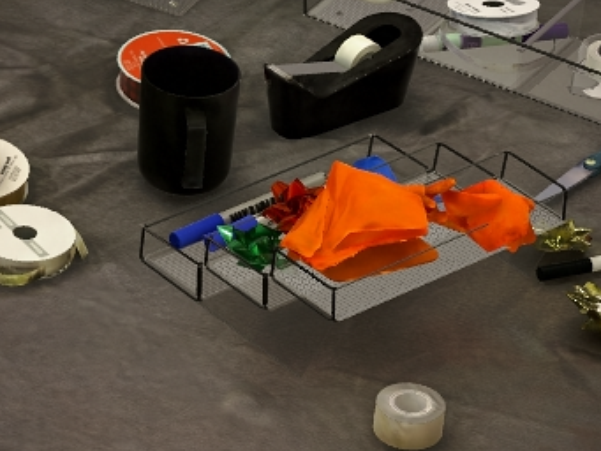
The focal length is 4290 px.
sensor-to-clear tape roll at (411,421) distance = 3.28 meters
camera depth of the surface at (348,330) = 3.42 meters
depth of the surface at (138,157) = 3.57 meters
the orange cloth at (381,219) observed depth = 3.31 meters
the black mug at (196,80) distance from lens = 3.58 meters
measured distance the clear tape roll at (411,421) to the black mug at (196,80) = 0.44 meters
